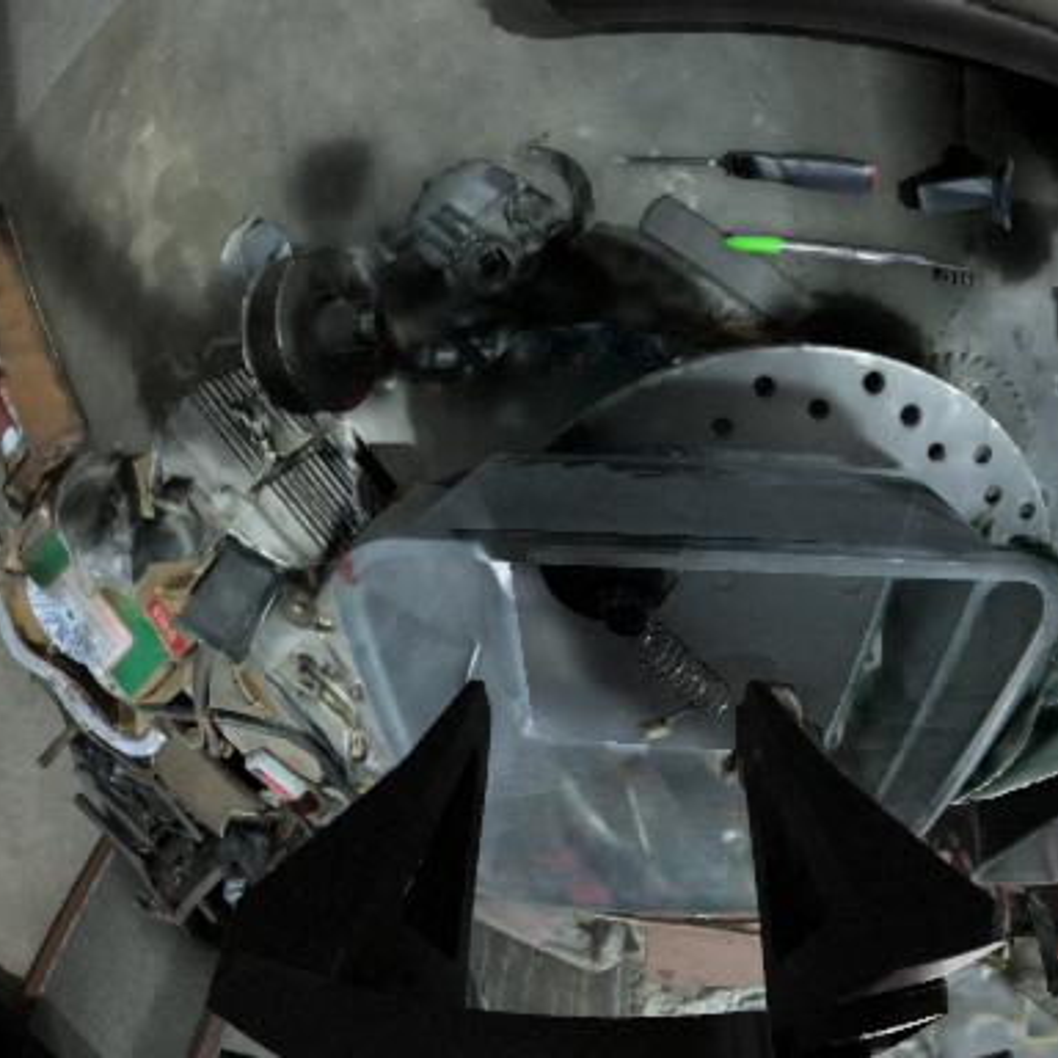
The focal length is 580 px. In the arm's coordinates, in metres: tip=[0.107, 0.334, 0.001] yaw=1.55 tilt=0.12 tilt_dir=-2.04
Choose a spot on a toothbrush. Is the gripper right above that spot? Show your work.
Toothbrush: pixel (764, 243)
Spot straight below the gripper: (632, 577)
Offset right in the picture ≈ 0.063 m
Offset up in the picture ≈ 0.079 m
Picture right, in the arm's axes = (cos(yaw), sin(yaw)) = (cos(1.55), sin(1.55)) = (0.021, 1.000)
Picture up, in the arm's axes = (-sin(yaw), cos(yaw)) = (-1.000, 0.021)
Move = offset right × picture right + offset up × picture up = 0.063 × (0.021, 1.000) + 0.079 × (-1.000, 0.021) = (-0.078, 0.065) m
Target = tip + move = (0.107, 0.334) + (-0.078, 0.065) = (0.029, 0.399) m
Distance to move = √((-0.078)² + 0.065²) = 0.102 m
Lined up (within 0.02 m)? 0.102 ≥ 0.02, so no
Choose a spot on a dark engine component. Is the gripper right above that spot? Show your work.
Dark engine component: pixel (442, 359)
Spot straight below the gripper: (632, 577)
Offset right in the picture ≈ -0.140 m
Offset up in the picture ≈ 0.006 m
Picture right, in the arm's axes = (cos(yaw), sin(yaw)) = (cos(1.55), sin(1.55)) = (0.021, 1.000)
Picture up, in the arm's axes = (-sin(yaw), cos(yaw)) = (-1.000, 0.021)
Move = offset right × picture right + offset up × picture up = -0.140 × (0.021, 1.000) + 0.006 × (-1.000, 0.021) = (-0.009, -0.140) m
Target = tip + move = (0.107, 0.334) + (-0.009, -0.140) = (0.098, 0.194) m
Distance to move = √((-0.009)² + (-0.140)²) = 0.140 m
Lined up (within 0.02 m)? 0.140 ≥ 0.02, so no
